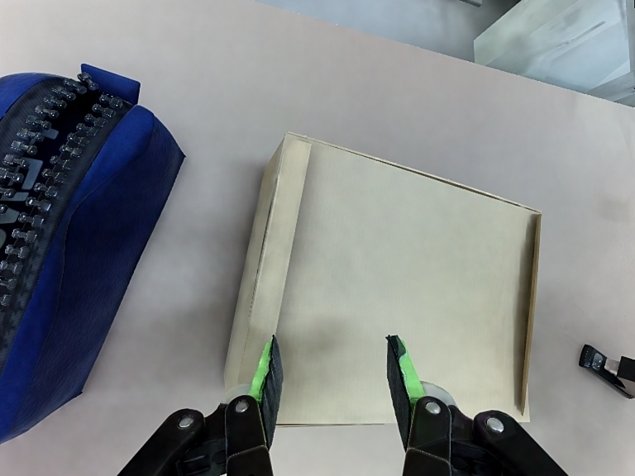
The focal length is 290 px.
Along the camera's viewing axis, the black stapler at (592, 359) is 39.4 centimetres out.
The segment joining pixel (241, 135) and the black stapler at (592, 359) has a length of 53.2 centimetres.
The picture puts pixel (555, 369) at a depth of 38.4 centimetres.
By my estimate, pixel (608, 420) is 41.4 centimetres from the camera.
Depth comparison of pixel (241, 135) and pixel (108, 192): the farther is pixel (241, 135).
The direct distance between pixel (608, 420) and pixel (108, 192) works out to 65.6 centimetres.
